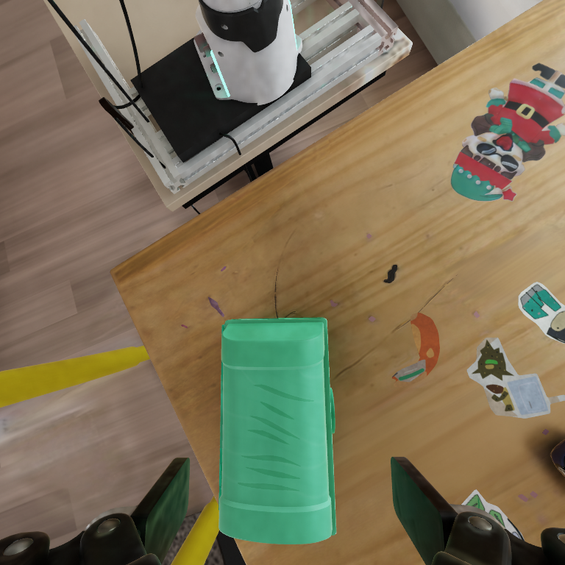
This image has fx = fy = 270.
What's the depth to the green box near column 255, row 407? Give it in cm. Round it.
Looks like 16 centimetres.

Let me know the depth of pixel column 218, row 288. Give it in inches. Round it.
It's roughly 11 inches from the lens.

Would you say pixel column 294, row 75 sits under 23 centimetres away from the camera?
no

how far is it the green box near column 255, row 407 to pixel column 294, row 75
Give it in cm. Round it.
It's about 55 centimetres.

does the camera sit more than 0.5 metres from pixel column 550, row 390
no

